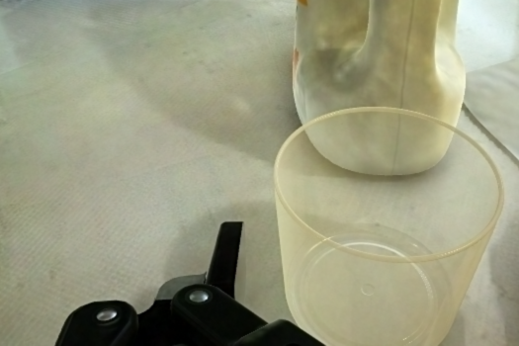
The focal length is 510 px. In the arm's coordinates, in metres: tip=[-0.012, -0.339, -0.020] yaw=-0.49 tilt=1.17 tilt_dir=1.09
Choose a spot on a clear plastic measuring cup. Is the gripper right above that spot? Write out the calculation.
Clear plastic measuring cup: pixel (409, 227)
Going straight down, the gripper lands at: (369, 283)
Gap right in the image ≈ 0.018 m
Gap up in the image ≈ 0.021 m
Image right, in the arm's axes = (cos(yaw), sin(yaw)) = (cos(-0.49), sin(-0.49)) = (0.882, -0.471)
Image up, in the arm's axes = (-sin(yaw), cos(yaw)) = (0.471, 0.882)
Move = gap right · image right + gap up · image up = 0.018 · (0.882, -0.471) + 0.021 · (0.471, 0.882) = (0.026, 0.010) m
New position = tip + move = (-0.012, -0.339) + (0.026, 0.010) = (0.014, -0.329) m
Length of the move = √(0.026² + 0.010²) = 0.028 m
Lined up (within 0.02 m)? 0.028 ≥ 0.02, so no
